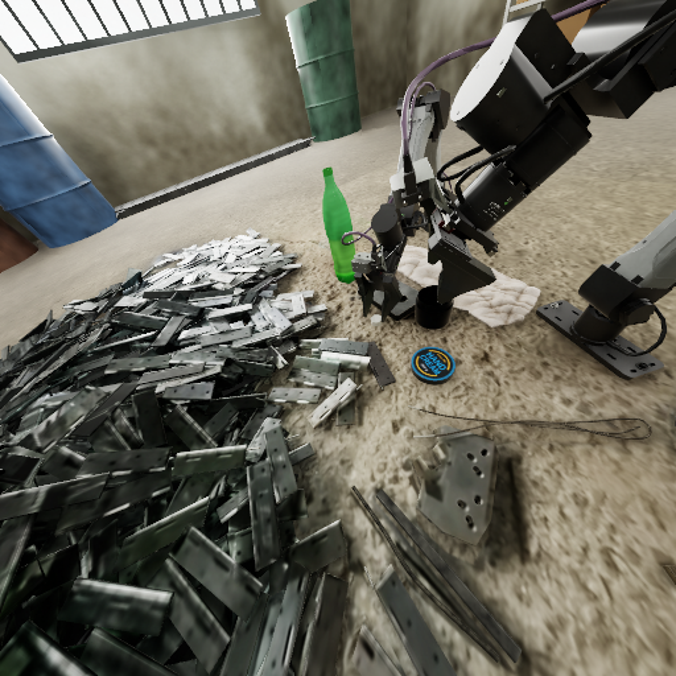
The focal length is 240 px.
- the dark steel bar near (x=435, y=560) to the loose hinge near (x=305, y=363) straight line: 40.8 cm
- shallower of the dark steel bar near (x=435, y=560) and point (x=137, y=461): the dark steel bar near (x=435, y=560)
- point (x=197, y=263) observed depth: 109.5 cm
- lens-to-loose hinge near (x=305, y=363) distance: 57.7 cm
- the drilled metal bracket near (x=461, y=468) depth estimate: 36.2 cm
- depth at point (x=388, y=398): 48.4 cm
- point (x=650, y=372) depth: 40.9 cm
- nearest pick (point (x=308, y=626), point (x=297, y=412)): point (x=308, y=626)
